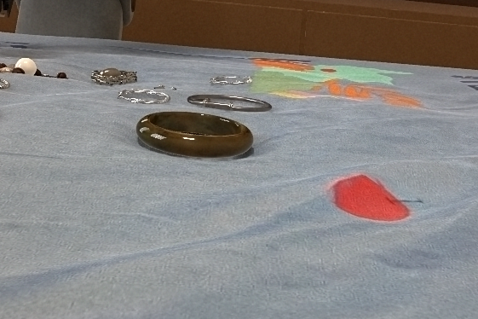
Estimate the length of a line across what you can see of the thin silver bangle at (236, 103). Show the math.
True span ≈ 6.9 cm
Edges: (186, 99), (271, 106)
Apparent span = √((271 - 186)² + (106 - 99)²) = 85 px
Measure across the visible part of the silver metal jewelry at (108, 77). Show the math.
True span ≈ 4.2 cm
Edges: (91, 77), (136, 77)
Apparent span = 136 - 91 = 45 px
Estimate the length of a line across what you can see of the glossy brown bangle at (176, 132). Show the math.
True span ≈ 7.5 cm
Edges: (136, 128), (253, 141)
Apparent span = √((253 - 136)² + (141 - 128)²) = 118 px
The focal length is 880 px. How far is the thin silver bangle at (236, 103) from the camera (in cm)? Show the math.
Depth = focal length · true span / apparent span = 880 · 6.9 / 85 = 71.4 cm
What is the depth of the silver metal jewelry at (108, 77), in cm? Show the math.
Depth = focal length · true span / apparent span = 880 · 4.2 / 45 = 82.1 cm
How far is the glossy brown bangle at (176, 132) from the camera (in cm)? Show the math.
Depth = focal length · true span / apparent span = 880 · 7.5 / 118 = 55.9 cm
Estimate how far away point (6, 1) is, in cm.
80.6
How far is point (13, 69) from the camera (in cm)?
75.8
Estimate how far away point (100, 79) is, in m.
0.802
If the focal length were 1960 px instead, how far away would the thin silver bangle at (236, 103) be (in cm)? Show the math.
Depth = focal length · true span / apparent span = 1960 · 6.9 / 85 = 159.1 cm
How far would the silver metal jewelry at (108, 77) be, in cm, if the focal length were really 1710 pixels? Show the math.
Depth = focal length · true span / apparent span = 1710 · 4.2 / 45 = 159.6 cm
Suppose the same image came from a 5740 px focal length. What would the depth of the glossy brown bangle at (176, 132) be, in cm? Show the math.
Depth = focal length · true span / apparent span = 5740 · 7.5 / 118 = 364.8 cm
